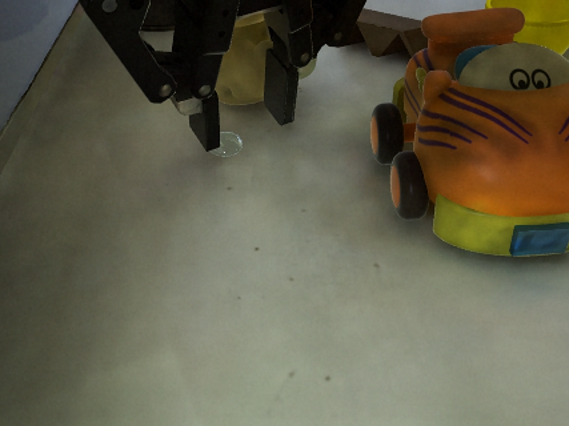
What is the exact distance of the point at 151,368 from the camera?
20.4 cm

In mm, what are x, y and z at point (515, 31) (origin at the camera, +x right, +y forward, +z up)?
(110, 270, 87)

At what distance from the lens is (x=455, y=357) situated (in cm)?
20.2

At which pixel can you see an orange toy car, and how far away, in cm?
(477, 88), 22.6 cm

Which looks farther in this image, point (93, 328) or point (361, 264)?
point (361, 264)

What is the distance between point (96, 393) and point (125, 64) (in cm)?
12.4

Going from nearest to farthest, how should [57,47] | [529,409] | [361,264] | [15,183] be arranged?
[529,409] → [361,264] → [15,183] → [57,47]

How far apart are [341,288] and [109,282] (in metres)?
0.098

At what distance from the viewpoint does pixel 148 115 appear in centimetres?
33.9

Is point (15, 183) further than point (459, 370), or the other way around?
point (15, 183)

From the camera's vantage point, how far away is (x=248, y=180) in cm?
28.6

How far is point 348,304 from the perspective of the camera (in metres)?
0.223

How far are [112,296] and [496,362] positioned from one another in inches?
5.93

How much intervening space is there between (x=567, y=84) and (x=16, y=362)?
0.239 m

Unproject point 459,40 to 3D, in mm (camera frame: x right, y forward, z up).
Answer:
(84, 270, 83)

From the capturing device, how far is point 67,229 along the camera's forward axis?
0.263 m

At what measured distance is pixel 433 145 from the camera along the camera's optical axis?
0.225m

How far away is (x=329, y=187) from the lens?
0.279m
